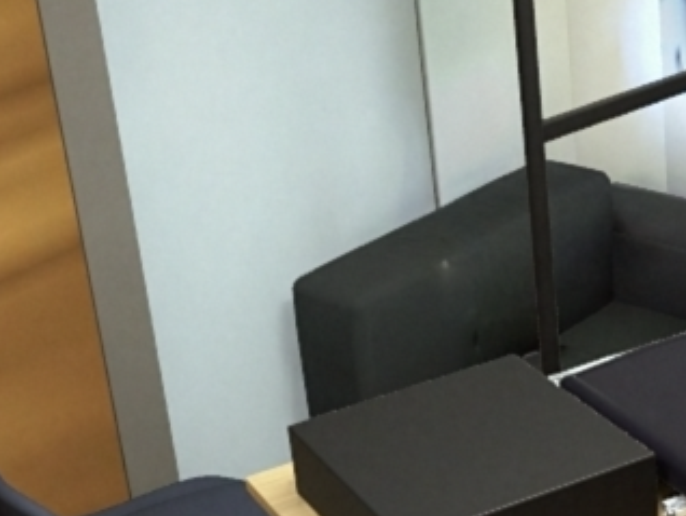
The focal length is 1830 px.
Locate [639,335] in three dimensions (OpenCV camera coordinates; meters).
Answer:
(0.738, 0.193, 4.544)

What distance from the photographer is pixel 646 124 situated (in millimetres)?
4870

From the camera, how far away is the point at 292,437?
2986 millimetres

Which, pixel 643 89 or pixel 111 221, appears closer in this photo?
pixel 643 89

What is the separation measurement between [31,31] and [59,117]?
0.192 meters

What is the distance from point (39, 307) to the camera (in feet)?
12.668

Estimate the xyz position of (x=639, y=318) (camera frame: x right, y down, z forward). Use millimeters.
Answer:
(753, 153, 4637)

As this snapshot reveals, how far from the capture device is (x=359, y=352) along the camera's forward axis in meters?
4.155

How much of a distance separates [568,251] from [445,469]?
1.828 metres

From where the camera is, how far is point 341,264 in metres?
4.282

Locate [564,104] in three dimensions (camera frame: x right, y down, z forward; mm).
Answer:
(605, -419, 5005)

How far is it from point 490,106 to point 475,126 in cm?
7.2

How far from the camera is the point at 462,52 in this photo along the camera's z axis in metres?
4.663

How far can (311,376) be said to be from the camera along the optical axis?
4.305 meters

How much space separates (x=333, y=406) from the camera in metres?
4.284

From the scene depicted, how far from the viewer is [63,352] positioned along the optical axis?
154.76 inches

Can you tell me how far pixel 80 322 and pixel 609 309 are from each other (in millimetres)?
1463

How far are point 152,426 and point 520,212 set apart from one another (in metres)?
1.042

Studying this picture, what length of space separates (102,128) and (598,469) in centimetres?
155.1
